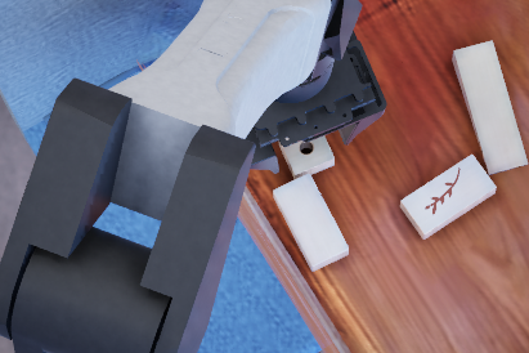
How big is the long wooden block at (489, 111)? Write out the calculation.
Real size ≈ 9.1 cm
Opposite edges: (471, 46), (506, 169)
Apparent size = √((506 − 471)² + (169 − 46)²) = 128 px
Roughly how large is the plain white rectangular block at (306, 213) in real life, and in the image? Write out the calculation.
Real size ≈ 6.3 cm
Opposite edges: (290, 181), (331, 262)
Apparent size = √((331 − 290)² + (262 − 181)²) = 91 px
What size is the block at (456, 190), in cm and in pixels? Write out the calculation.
Real size ≈ 6.2 cm
Opposite edges: (410, 221), (484, 172)
Apparent size = √((484 − 410)² + (221 − 172)²) = 89 px
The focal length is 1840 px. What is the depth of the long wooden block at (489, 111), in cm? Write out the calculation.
Distance from the camera = focal length × real size / apparent size = 1840 × 9.1 / 128 = 130.8 cm
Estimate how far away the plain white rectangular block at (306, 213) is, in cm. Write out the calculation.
Distance from the camera = focal length × real size / apparent size = 1840 × 6.3 / 91 = 127.4 cm
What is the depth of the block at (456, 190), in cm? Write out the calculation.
Distance from the camera = focal length × real size / apparent size = 1840 × 6.2 / 89 = 128.2 cm
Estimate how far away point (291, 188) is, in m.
1.27
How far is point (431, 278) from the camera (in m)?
1.26
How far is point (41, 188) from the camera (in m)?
0.82
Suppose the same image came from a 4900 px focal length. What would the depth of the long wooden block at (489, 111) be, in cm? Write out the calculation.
Distance from the camera = focal length × real size / apparent size = 4900 × 9.1 / 128 = 348.4 cm
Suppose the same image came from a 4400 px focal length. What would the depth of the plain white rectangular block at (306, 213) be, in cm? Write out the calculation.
Distance from the camera = focal length × real size / apparent size = 4400 × 6.3 / 91 = 304.6 cm
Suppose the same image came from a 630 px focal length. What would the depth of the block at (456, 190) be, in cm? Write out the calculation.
Distance from the camera = focal length × real size / apparent size = 630 × 6.2 / 89 = 43.9 cm
